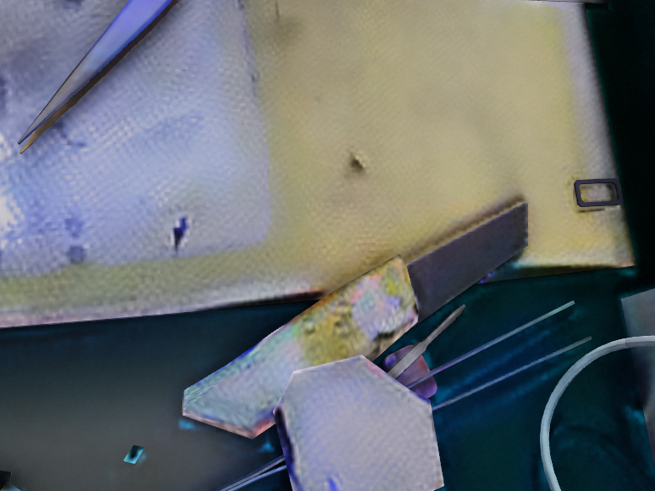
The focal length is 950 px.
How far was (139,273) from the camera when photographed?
0.271 meters

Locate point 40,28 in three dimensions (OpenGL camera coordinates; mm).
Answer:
(-85, 64, -282)

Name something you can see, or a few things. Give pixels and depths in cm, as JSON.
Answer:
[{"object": "small dark gasket", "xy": [619, 198], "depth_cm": 31.3}, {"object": "thin tools", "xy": [447, 364], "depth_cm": 28.2}, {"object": "blue tweezers", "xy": [119, 37], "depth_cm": 27.8}, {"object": "flat angular strip", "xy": [383, 302], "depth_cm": 27.9}, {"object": "white cable", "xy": [559, 389], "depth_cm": 27.8}]

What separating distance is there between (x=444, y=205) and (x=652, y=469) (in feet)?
0.346

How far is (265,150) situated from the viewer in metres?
0.290

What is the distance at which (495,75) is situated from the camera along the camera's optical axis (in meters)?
0.316

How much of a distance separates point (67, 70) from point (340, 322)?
0.360 feet

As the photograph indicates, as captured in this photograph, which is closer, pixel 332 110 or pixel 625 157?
pixel 332 110

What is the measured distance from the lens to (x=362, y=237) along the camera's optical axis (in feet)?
0.954

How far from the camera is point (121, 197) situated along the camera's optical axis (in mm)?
275

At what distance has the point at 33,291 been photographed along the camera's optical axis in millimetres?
263

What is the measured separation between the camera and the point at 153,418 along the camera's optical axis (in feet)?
0.868

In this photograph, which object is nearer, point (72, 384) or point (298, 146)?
point (72, 384)

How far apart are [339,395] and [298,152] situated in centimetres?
7.6

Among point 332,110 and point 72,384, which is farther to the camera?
point 332,110

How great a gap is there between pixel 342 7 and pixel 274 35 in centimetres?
2.6

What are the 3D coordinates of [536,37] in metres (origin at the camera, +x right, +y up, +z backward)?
(0.072, 0.071, -0.324)

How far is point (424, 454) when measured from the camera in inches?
10.75
